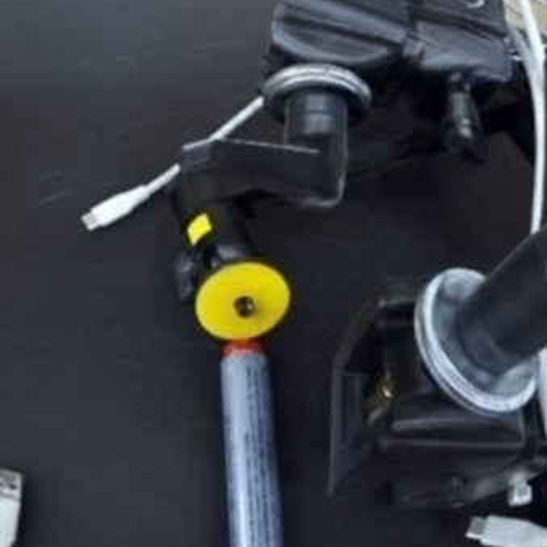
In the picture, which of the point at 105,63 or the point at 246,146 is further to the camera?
the point at 105,63

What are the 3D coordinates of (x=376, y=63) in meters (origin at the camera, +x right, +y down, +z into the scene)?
(0.034, -0.065, 0.160)

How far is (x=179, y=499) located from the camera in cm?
18.2

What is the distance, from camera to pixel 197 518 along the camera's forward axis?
179 millimetres

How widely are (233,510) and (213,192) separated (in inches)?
4.86

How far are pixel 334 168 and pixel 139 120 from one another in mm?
181

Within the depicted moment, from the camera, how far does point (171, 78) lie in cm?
32.7

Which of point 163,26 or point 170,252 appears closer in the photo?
point 170,252

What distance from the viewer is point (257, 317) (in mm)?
195

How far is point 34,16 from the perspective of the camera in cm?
36.7

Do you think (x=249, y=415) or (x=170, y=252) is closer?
(x=249, y=415)

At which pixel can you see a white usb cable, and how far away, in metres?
(520,539), 0.159 metres

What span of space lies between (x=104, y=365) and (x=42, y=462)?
47 millimetres

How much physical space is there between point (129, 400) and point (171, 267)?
6.7 centimetres

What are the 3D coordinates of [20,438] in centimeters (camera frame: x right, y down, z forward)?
(-9.7, 6.4, 18.5)

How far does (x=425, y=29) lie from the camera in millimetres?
161

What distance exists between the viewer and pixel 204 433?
199 mm

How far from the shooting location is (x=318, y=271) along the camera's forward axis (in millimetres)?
251
